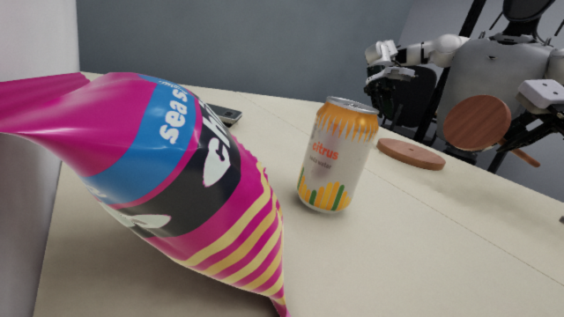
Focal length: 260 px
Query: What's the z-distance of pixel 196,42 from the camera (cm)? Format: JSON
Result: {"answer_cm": 81.4}
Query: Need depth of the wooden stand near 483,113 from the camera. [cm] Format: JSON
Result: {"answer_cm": 39.3}
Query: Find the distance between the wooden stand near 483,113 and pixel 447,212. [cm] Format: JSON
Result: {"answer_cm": 16.7}
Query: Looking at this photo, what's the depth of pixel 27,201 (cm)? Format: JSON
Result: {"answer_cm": 14.0}
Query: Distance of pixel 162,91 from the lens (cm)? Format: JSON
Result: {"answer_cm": 11.4}
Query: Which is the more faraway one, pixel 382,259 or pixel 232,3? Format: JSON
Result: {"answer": "pixel 232,3"}
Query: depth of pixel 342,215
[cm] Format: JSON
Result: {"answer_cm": 28.6}
